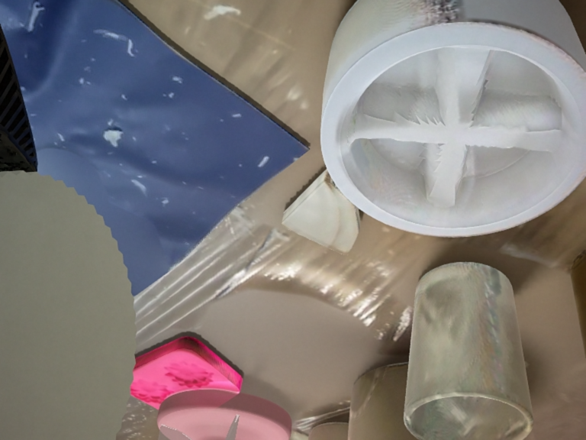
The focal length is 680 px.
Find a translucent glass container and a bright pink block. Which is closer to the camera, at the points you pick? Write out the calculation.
Translucent glass container: pixel (486, 379), depth ≈ 28.0 cm
Bright pink block: pixel (203, 372), depth ≈ 42.6 cm
Comparison: 28.0 < 42.6
Closer: translucent glass container
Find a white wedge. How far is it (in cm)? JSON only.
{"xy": [327, 222], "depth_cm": 30.7}
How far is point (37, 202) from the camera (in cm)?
16.9
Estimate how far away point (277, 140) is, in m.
0.283
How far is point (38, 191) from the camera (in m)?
0.170
